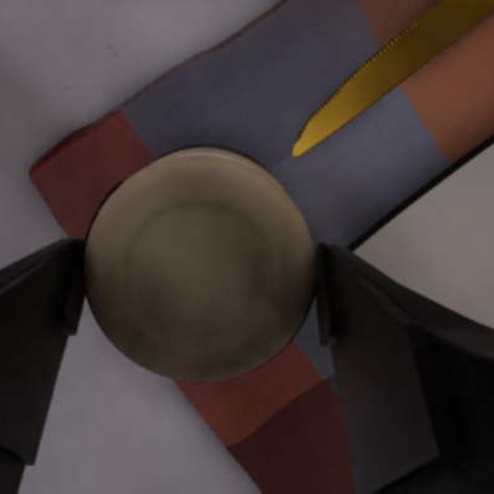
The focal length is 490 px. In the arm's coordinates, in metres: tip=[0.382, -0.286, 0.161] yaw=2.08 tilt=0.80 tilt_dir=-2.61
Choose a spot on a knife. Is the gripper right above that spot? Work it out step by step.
Knife: pixel (353, 95)
Spot straight below the gripper: (214, 206)
Gap right in the picture: about 0.060 m
Gap up in the picture: about 0.049 m
Picture right, in the arm's axes = (cos(yaw), sin(yaw)) = (cos(2.08), sin(2.08)) = (-0.487, 0.873)
Picture up, in the arm's axes = (-sin(yaw), cos(yaw)) = (-0.873, -0.487)
Move = gap right * picture right + gap up * picture up = 0.060 * (-0.487, 0.873) + 0.049 * (-0.873, -0.487) = (-0.072, 0.029) m
New position = tip + move = (0.382, -0.286) + (-0.072, 0.029) = (0.310, -0.257) m
Distance to move = sqrt((-0.072)^2 + 0.029^2) = 0.078 m
Lined up (within 0.02 m)? 0.078 >= 0.02, so no
